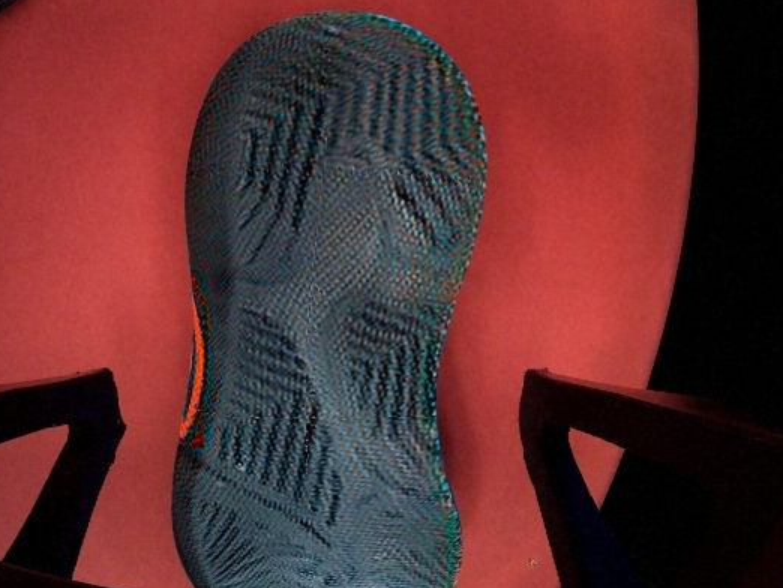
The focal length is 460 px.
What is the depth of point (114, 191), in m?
0.147
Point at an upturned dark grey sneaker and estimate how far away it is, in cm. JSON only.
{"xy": [311, 245], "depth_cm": 12.7}
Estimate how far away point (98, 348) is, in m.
0.156
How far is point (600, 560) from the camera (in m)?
0.066
